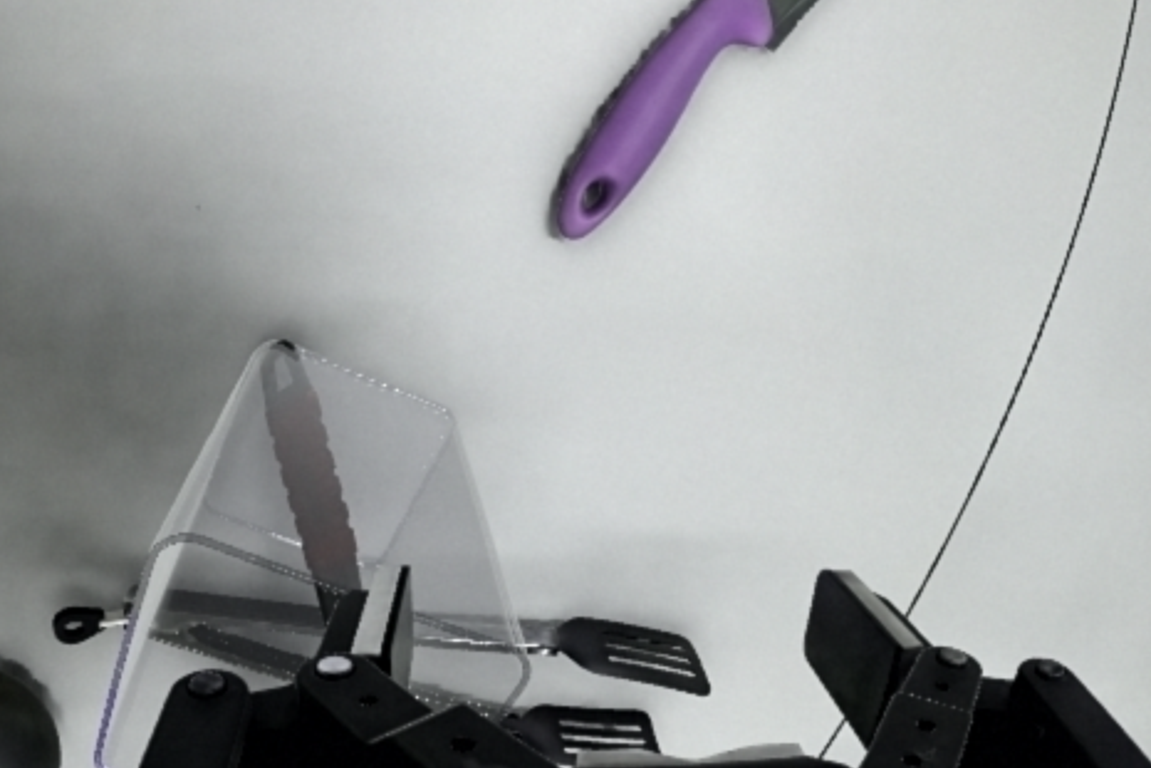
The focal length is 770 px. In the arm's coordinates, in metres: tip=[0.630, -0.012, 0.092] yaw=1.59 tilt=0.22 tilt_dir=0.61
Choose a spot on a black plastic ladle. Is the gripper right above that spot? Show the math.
Black plastic ladle: pixel (3, 719)
Spot straight below the gripper: (499, 331)
Offset right in the picture ≈ -0.262 m
Offset up in the picture ≈ -0.171 m
Picture right, in the arm's axes = (cos(yaw), sin(yaw)) = (cos(1.59), sin(1.59)) = (-0.019, 1.000)
Picture up, in the arm's axes = (-sin(yaw), cos(yaw)) = (-1.000, -0.019)
Move = offset right · picture right + offset up · picture up = -0.262 · (-0.019, 1.000) + (-0.171) · (-1.000, -0.019) = (0.176, -0.259) m
New position = tip + move = (0.630, -0.012) + (0.176, -0.259) = (0.806, -0.271) m
Length of the move = √(0.176² + (-0.259)²) = 0.313 m
Lined up (within 0.02 m)? 0.313 ≥ 0.02, so no
